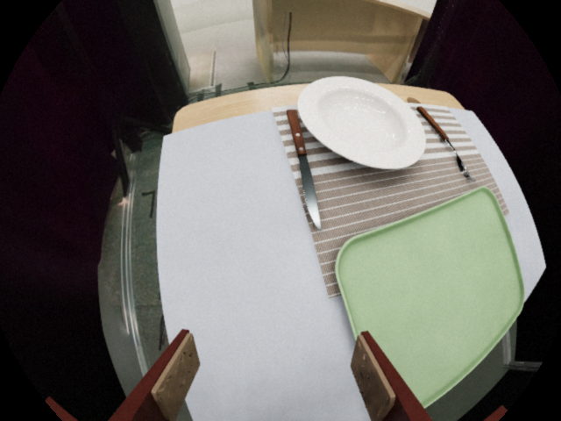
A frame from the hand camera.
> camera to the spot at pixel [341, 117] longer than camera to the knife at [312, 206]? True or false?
True
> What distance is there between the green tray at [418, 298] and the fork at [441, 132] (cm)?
32.0
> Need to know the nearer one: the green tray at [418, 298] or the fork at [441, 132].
green tray
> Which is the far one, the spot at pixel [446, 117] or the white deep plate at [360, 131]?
spot at pixel [446, 117]
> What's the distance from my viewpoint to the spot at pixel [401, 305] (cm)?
20.4
